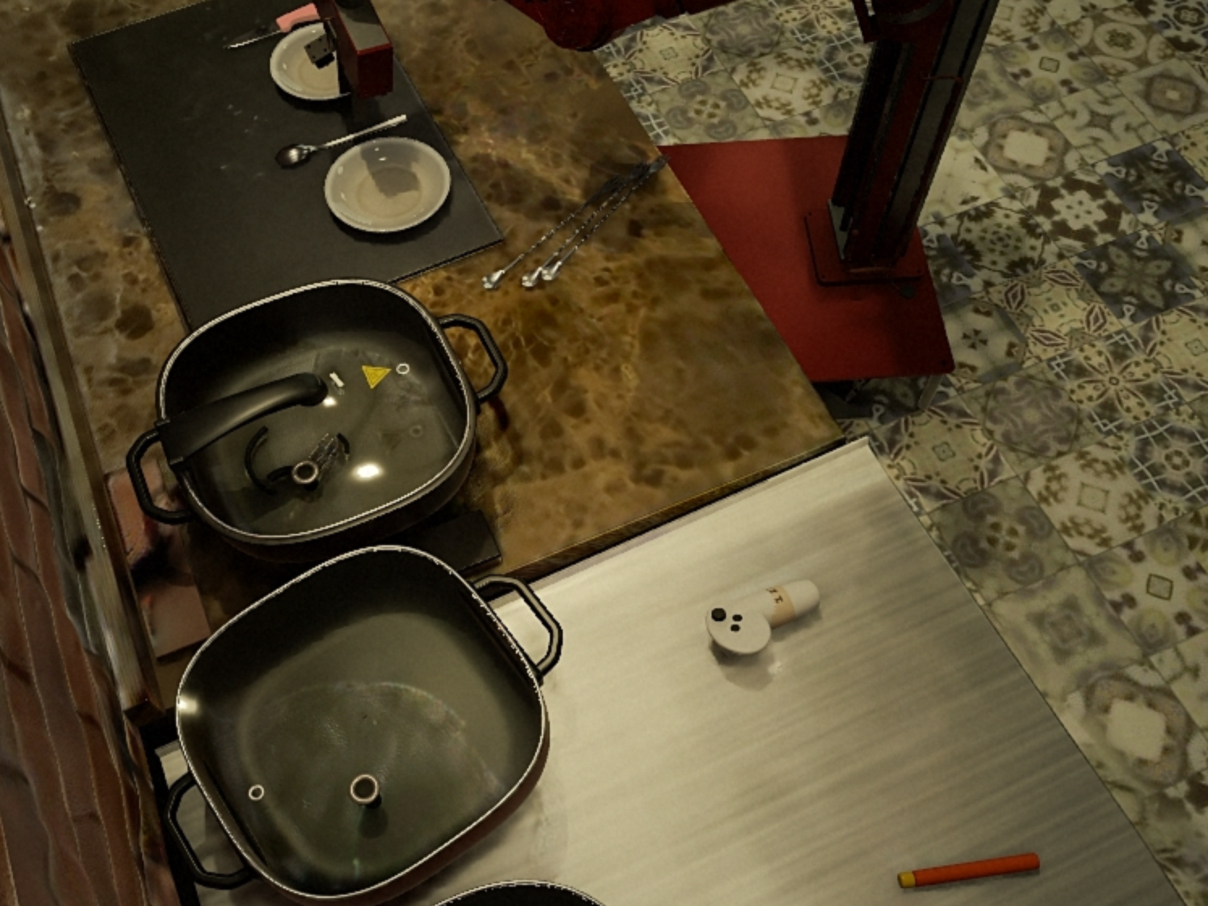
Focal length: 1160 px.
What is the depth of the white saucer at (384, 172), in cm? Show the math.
True size ≈ 15.9 cm
Edges: (325, 185), (449, 185)
Size in pixels = 449 - 325 = 124 px
Distance from the camera = focal length × true size / size in pixels = 1160 × 15.9 / 124 = 148.7 cm
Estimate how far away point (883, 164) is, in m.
1.842
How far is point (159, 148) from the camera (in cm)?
154.0
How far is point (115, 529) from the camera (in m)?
1.281
